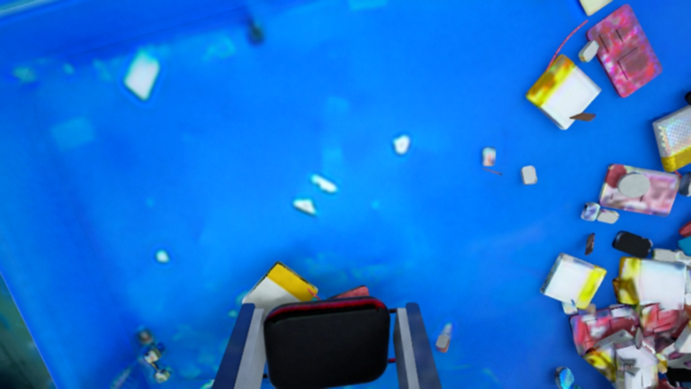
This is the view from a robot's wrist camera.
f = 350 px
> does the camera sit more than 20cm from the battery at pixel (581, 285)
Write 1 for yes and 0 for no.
0
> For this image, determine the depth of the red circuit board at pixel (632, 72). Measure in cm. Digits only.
12.5
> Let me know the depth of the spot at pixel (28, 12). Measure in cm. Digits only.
10.5
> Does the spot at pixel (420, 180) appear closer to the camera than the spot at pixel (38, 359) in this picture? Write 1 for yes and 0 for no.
1
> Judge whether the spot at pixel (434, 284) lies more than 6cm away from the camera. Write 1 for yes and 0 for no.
1
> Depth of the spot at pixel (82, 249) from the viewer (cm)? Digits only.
13.6
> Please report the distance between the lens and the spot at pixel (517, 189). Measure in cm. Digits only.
13.6
